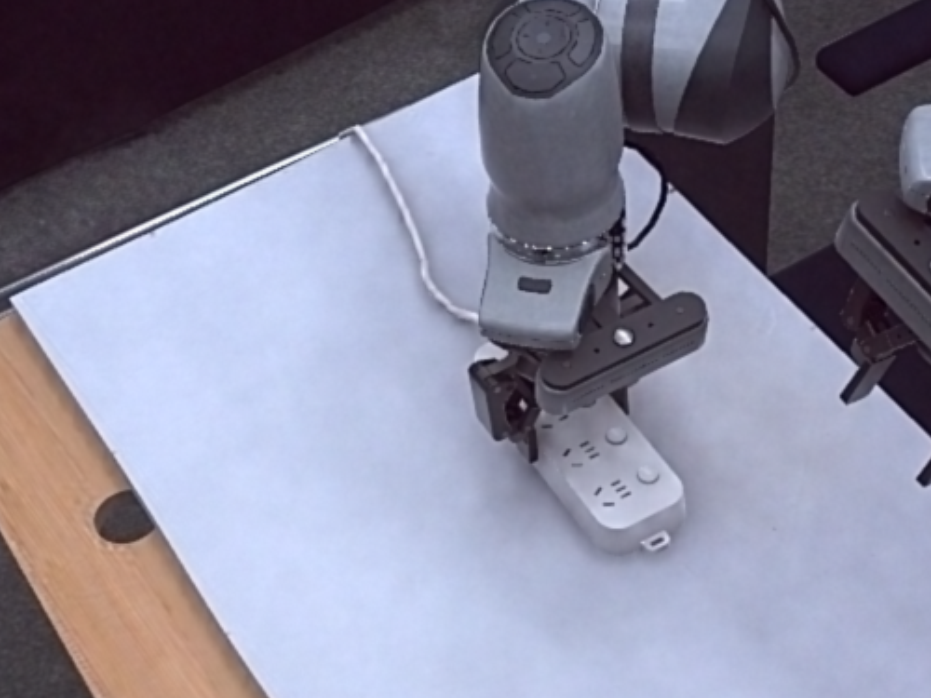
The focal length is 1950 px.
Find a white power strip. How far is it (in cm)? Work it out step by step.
Location: (611, 477)
Edge pixels: (567, 507), (649, 444)
Size in the image = √((649 − 567)² + (507 − 444)²) = 103 px
Real size ≈ 7.3 cm
Distance from the camera = focal length × real size / size in the image = 1950 × 7.3 / 103 = 138.2 cm
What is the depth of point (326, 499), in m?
1.421
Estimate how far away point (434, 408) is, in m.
1.461
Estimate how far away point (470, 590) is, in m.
1.357
